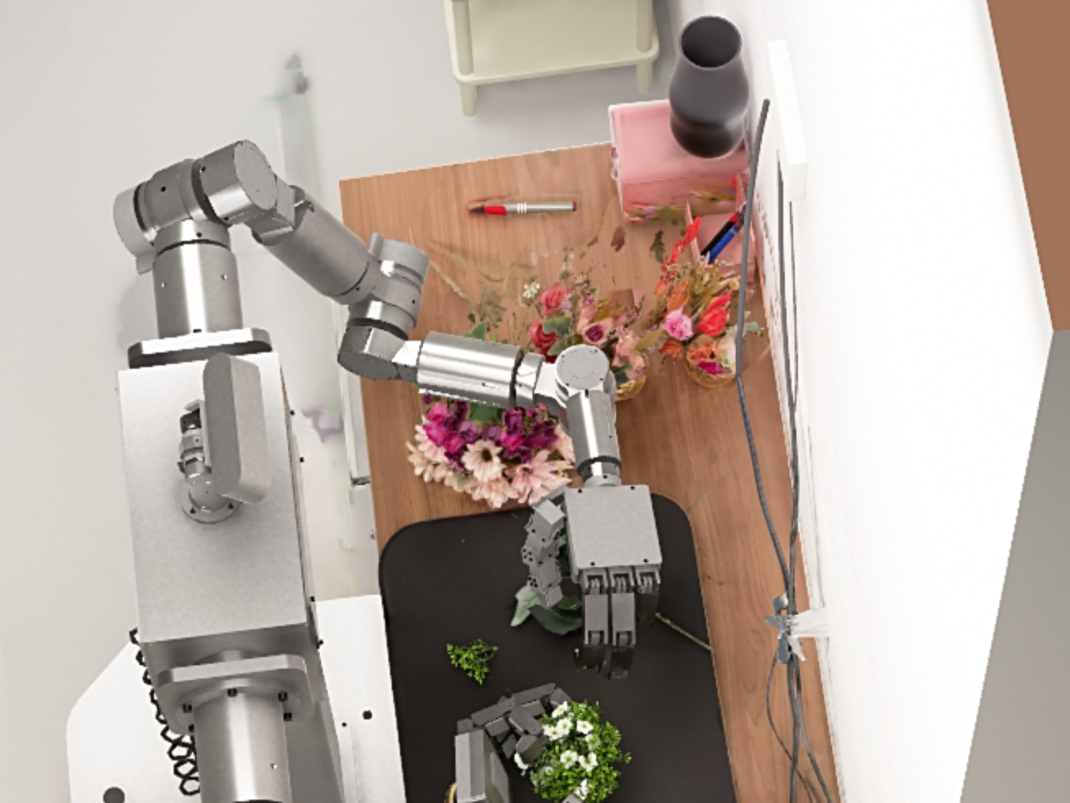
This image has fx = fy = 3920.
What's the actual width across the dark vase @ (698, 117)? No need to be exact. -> 9 centimeters
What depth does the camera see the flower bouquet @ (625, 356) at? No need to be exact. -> 459 centimeters
